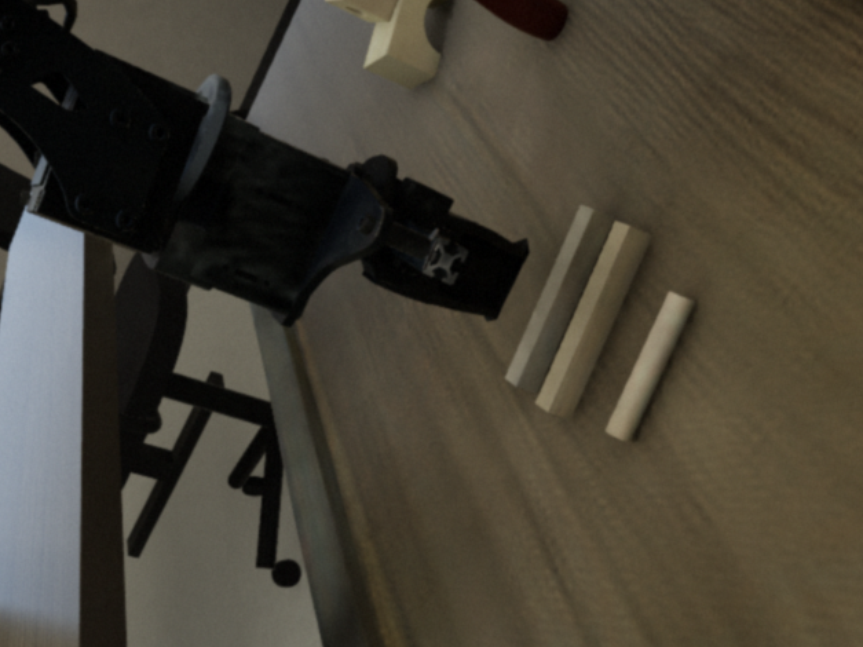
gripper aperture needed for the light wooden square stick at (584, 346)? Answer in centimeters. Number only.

1.3

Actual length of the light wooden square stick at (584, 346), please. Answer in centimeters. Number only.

6.9

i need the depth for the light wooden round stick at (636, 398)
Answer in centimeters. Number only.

36.0

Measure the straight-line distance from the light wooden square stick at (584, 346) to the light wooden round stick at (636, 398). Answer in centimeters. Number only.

3.7

